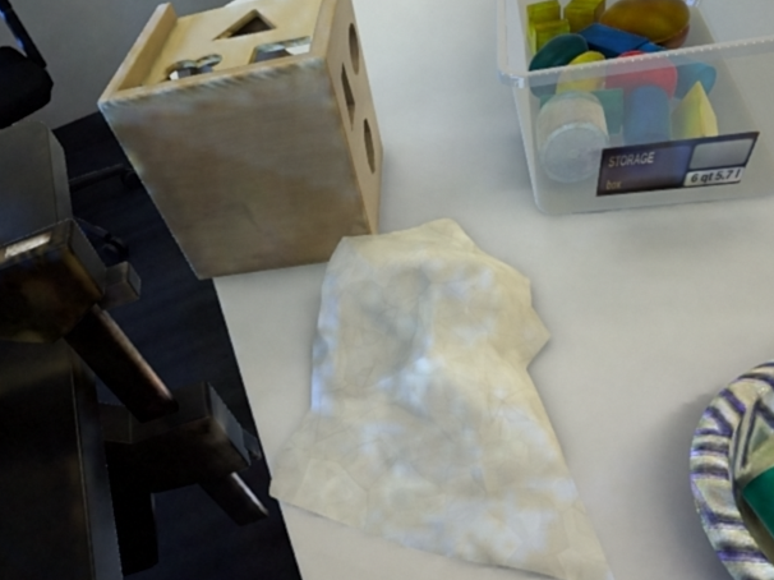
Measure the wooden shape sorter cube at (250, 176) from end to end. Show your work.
Real span ≈ 19.0 cm
Edges: (215, 9), (270, 269)
Span in the image = √((270 − 215)² + (269 − 9)²) = 266 px
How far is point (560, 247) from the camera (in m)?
0.398
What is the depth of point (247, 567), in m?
1.118
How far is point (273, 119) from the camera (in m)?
0.355
